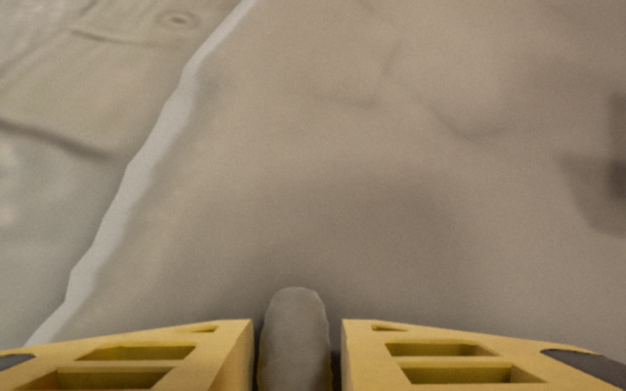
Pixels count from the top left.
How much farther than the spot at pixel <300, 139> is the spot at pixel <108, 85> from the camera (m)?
Approximately 0.025 m
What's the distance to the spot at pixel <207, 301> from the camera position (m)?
Approximately 0.093 m
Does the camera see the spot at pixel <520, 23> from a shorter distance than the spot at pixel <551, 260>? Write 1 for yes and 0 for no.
0
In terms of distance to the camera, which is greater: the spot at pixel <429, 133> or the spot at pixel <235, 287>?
The spot at pixel <429, 133>
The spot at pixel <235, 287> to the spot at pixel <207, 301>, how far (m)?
Approximately 0.005 m
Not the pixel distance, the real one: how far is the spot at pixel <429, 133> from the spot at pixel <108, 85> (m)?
Approximately 0.088 m
